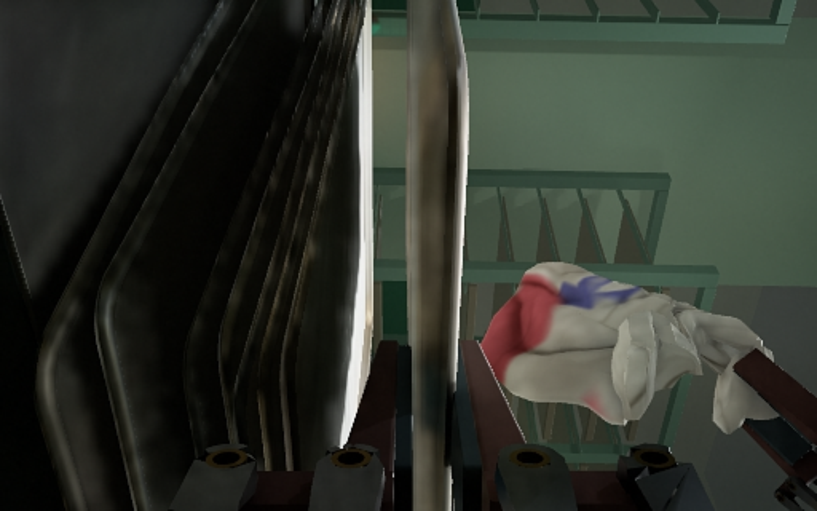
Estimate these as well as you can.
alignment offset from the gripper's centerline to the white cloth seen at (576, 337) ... right: 10 cm / down: 10 cm
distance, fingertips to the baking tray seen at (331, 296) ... 24 cm
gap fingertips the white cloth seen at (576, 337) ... 35 cm
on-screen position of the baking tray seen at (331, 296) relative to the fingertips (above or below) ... above
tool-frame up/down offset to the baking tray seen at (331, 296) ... down: 4 cm
